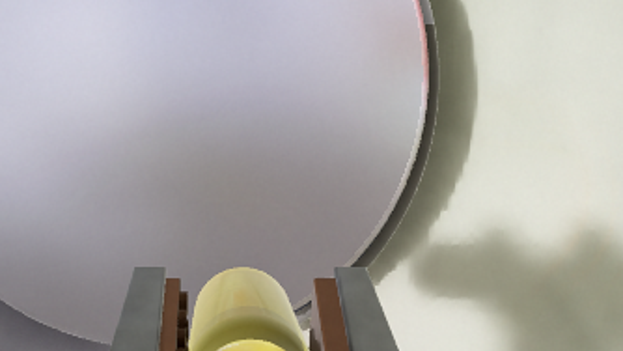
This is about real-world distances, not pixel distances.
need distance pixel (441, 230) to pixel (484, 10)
68 millimeters
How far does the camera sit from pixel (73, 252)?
226 millimeters
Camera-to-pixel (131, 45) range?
224 millimeters
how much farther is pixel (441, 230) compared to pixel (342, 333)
167 millimeters
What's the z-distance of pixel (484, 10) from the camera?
274 millimeters
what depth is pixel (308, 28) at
229 millimeters
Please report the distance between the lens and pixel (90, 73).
223 millimeters
